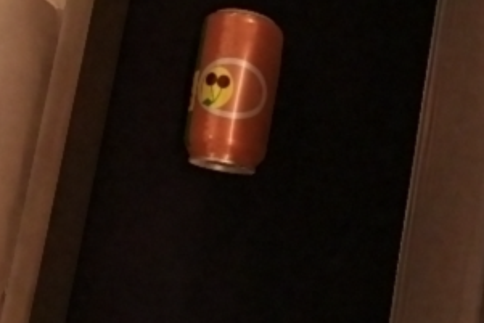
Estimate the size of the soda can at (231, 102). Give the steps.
Actual size: about 13.4 cm
Edge pixels: (220, 171), (247, 9)
Size in the image = sqrt((247 - 220)^2 + (171 - 9)^2) = 164 px
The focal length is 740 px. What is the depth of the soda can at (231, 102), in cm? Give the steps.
Distance = focal length * actual size / size in the image = 740 * 13.4 / 164 = 60.5 cm
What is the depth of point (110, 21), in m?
0.56
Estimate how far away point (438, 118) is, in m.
0.38
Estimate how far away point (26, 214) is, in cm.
48.1
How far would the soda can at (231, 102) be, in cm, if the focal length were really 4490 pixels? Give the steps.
Distance = focal length * actual size / size in the image = 4490 * 13.4 / 164 = 366.9 cm
